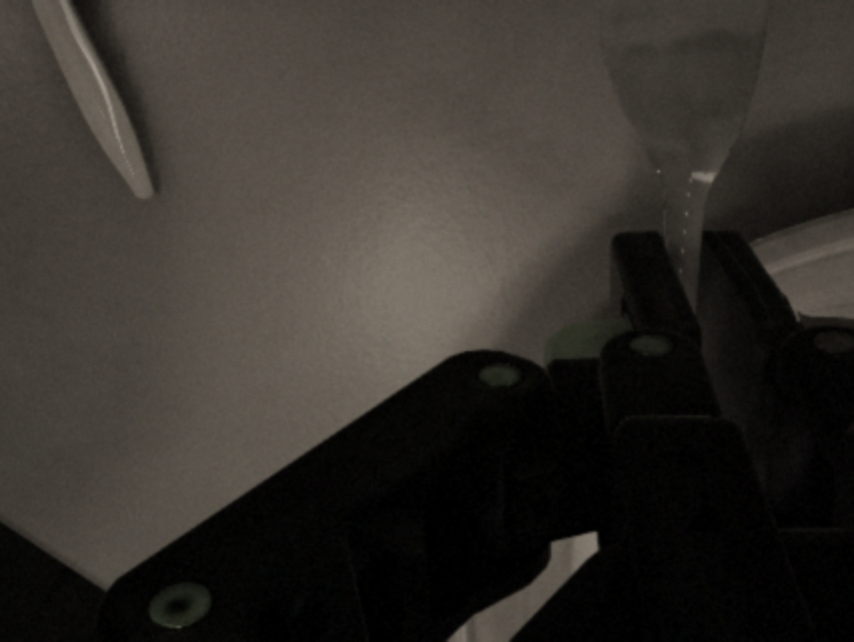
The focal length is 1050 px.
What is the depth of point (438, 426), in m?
0.111
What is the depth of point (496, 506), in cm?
12.2
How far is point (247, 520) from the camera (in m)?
0.098
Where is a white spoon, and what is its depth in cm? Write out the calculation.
Pixel: (95, 99)
Opposite edges: (78, 105), (116, 86)
Span in pixels = sqrt((116 - 78)^2 + (105 - 86)^2) = 42 px
Real span ≈ 1.0 cm
Depth = focal length * real span / span in pixels = 1050 * 1.0 / 42 = 25.0 cm
